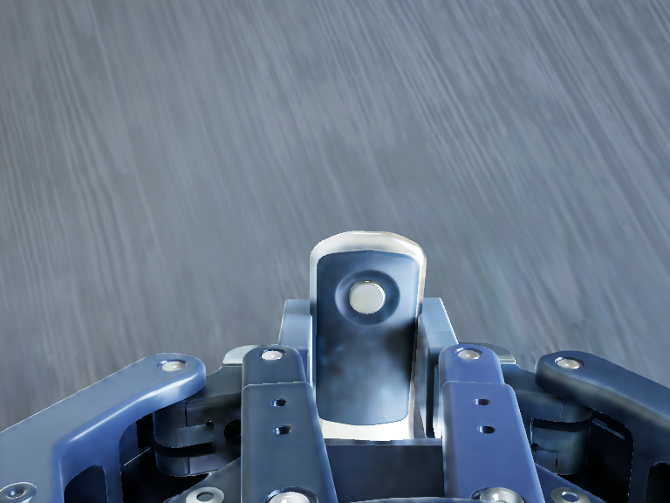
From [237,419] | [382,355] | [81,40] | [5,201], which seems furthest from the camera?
[81,40]

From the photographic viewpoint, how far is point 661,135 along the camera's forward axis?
362 mm

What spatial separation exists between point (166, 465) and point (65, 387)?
227mm

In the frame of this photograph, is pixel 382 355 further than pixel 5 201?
No

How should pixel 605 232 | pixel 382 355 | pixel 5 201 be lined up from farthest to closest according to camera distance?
pixel 5 201 → pixel 605 232 → pixel 382 355

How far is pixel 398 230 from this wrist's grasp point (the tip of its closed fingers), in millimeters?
172

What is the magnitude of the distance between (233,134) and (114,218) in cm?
7.7

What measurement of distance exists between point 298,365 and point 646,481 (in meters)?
0.064

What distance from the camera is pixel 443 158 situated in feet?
1.200

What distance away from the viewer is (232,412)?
13.4 cm

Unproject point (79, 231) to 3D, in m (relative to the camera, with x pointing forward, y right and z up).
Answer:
(0.364, -0.133, 0.010)

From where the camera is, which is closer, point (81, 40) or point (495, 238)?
point (495, 238)

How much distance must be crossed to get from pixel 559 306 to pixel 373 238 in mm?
204

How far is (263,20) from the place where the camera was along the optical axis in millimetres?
401

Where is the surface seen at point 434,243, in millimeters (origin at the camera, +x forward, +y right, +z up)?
(351, 50, 4)

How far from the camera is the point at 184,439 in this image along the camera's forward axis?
133 mm

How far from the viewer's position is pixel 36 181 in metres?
0.376

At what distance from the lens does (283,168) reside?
36.9 cm

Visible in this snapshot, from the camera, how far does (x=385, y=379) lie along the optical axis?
17.6 centimetres

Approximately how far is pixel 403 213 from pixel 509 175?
5.8cm

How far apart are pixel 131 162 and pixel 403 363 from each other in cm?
24.9

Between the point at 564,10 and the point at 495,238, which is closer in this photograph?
the point at 495,238

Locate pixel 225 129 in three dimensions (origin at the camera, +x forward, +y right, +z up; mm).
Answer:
(379, -59, 66)

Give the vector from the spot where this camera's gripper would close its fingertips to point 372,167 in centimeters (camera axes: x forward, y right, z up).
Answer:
(18.0, 1.2, 6.7)

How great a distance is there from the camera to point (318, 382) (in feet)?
0.583

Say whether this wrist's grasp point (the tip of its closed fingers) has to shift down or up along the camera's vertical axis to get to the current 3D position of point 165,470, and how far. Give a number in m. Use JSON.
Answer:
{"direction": "down", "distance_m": 0.020}

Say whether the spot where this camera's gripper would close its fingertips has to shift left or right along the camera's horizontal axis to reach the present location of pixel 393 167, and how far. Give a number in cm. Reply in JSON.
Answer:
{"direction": "right", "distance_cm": 2.3}
